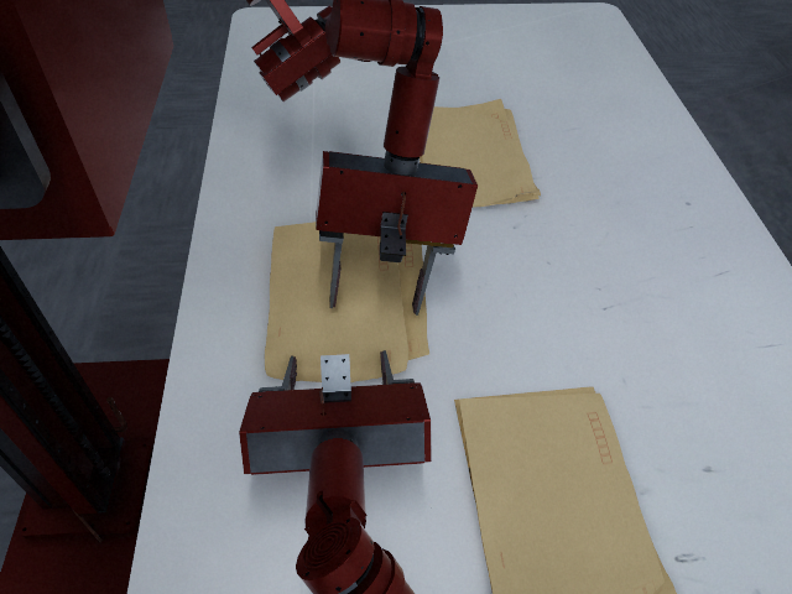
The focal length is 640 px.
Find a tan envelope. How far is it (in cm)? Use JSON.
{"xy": [546, 506], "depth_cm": 62.1}
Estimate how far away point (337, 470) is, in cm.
47.7
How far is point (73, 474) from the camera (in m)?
0.962
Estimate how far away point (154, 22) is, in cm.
62.5
